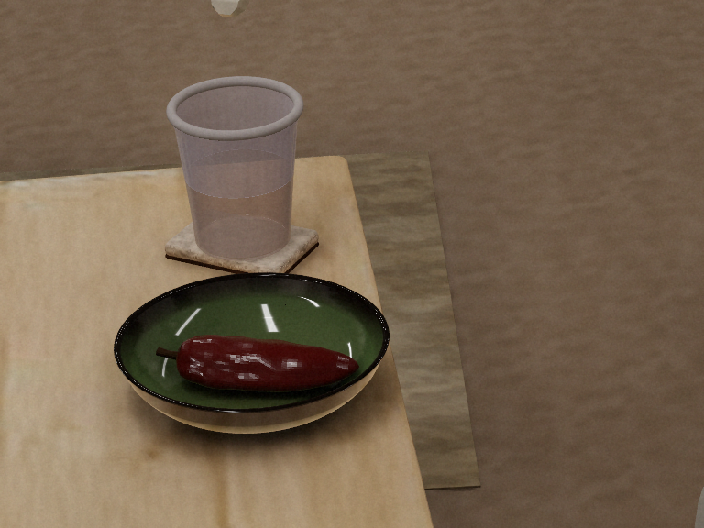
Compute the depth of the translucent plastic cup at (236,220) in camera coordinates. (Unit: metres)
2.03 metres

From where this photo was taken, how far away is the flat rectangular slab at (191,250) (metres)?
2.07 metres

Find the depth of the spot at pixel (610,252). (Unit: metres)
2.98 metres

Of the red pepper at (225,358) and the spot at pixel (161,123), which lies nearer to the camera?
the red pepper at (225,358)

Camera distance of the spot at pixel (671,211) (metres)?
3.06 metres

Find the depth of the spot at pixel (407,388). (Unit: metres)
2.73 metres

